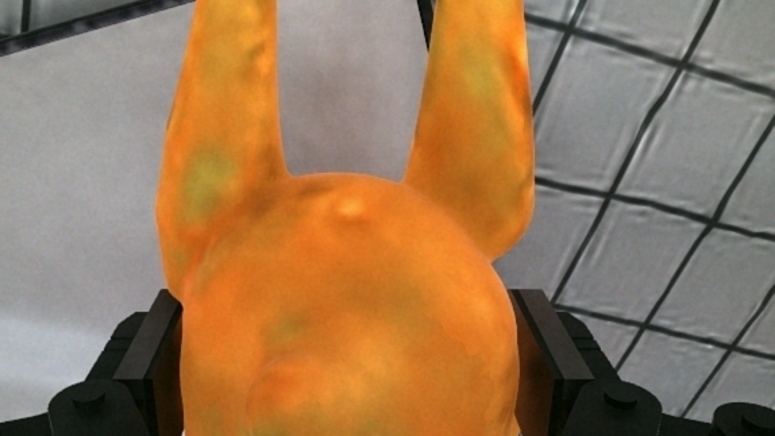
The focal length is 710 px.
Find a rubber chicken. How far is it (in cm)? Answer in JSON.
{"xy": [338, 402], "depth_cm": 10.1}
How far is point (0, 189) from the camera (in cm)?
22.8
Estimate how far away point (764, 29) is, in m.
0.213
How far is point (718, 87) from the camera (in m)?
0.221
